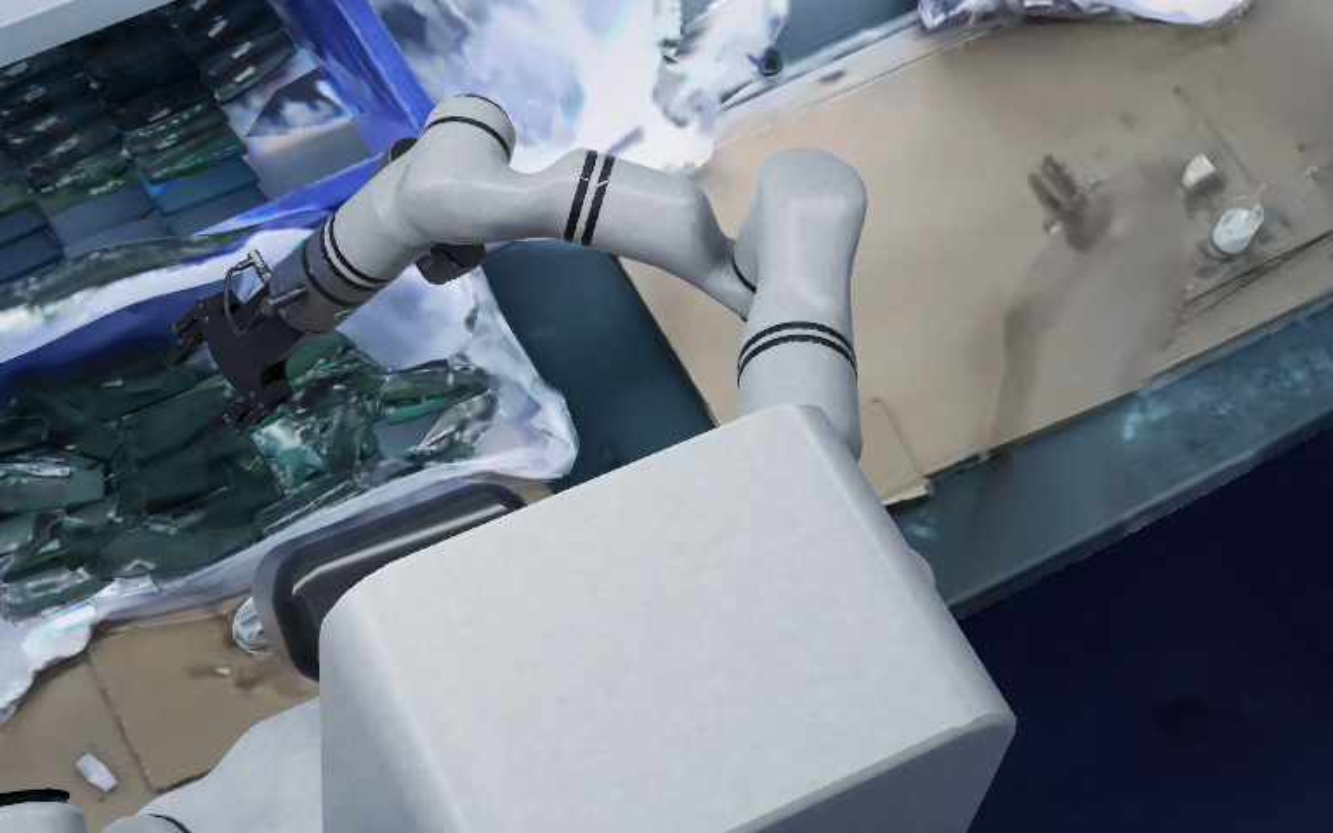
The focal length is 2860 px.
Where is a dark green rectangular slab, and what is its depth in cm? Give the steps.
Pixel: (170, 415)
Endpoints: (132, 442), (230, 393)
Size in pixels = √((230 − 132)² + (442 − 393)²) = 110 px
True size ≈ 8.0 cm
Distance = focal length × true size / size in pixels = 2860 × 8.0 / 110 = 208.0 cm
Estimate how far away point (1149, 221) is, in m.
2.289
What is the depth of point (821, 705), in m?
1.051
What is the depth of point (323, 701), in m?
1.124
